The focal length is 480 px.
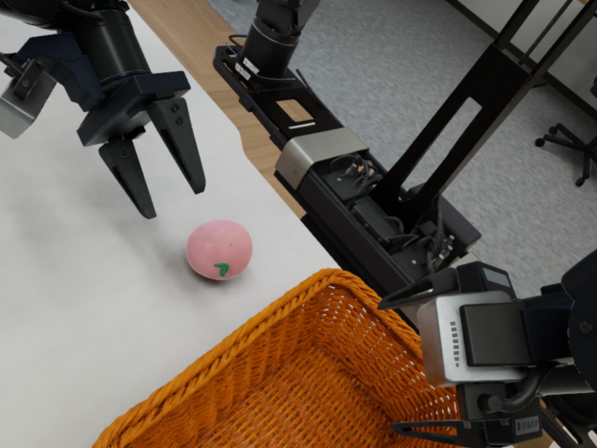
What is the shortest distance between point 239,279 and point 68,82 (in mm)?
253

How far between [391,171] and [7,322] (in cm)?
50.5

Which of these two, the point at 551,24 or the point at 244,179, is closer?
the point at 551,24

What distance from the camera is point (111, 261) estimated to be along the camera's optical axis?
0.477 m

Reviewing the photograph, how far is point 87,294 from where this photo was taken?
1.457 ft

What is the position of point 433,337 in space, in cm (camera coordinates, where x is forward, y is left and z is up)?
(23.3, -6.5, -5.5)

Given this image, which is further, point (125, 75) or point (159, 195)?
point (159, 195)

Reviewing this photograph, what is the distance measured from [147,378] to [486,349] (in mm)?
301

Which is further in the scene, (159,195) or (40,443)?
(159,195)

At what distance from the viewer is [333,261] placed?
0.603m

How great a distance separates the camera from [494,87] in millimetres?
572

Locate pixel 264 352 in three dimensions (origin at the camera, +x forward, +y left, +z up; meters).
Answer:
(0.419, 0.030, -0.112)

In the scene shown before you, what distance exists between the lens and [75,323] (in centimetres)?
42.2

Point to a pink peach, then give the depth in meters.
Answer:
(217, 244), 0.481 meters

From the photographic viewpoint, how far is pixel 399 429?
1.108 feet

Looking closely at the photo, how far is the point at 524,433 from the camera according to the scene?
28.2cm

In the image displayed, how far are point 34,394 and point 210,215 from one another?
10.47 inches

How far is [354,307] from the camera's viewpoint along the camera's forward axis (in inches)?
18.50
